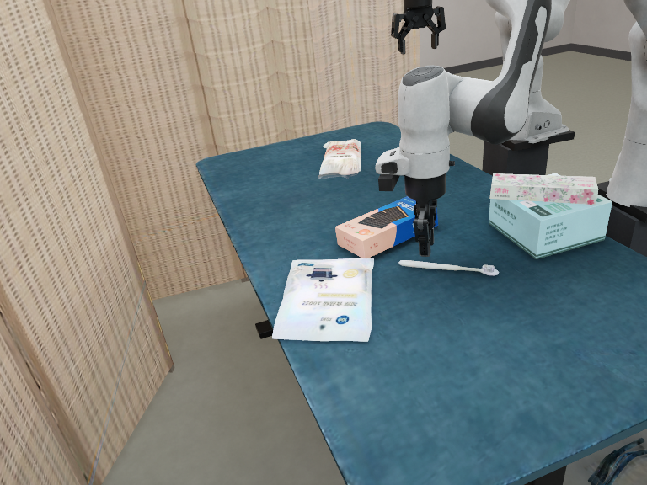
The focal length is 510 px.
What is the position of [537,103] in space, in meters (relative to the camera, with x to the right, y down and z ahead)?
(0.628, -0.410, 1.510)

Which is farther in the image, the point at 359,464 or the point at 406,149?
the point at 406,149

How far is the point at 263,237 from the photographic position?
3.989 feet

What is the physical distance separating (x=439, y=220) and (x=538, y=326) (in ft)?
1.340

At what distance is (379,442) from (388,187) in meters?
0.447

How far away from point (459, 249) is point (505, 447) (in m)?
0.493

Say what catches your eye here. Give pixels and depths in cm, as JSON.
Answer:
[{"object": "white packet", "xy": [340, 299], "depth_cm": 95.1}, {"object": "floral toothpaste box", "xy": [576, 190], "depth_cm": 100.8}, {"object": "speakerphone box", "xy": [574, 229], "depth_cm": 101.6}, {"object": "white toothbrush", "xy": [493, 272], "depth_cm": 99.1}]

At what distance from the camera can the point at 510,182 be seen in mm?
1060

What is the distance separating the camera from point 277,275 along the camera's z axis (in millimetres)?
1068

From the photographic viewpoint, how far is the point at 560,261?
1011 mm

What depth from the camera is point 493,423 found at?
696mm

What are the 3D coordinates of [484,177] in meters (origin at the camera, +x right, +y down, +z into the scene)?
(0.436, -0.176, 1.387)

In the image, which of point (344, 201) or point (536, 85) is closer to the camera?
point (344, 201)

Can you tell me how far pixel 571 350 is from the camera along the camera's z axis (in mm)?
800

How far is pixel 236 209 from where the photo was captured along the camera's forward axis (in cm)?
136.8

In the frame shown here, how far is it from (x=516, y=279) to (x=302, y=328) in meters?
0.419

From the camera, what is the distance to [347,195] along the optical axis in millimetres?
1372

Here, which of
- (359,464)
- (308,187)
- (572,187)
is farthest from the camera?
(308,187)
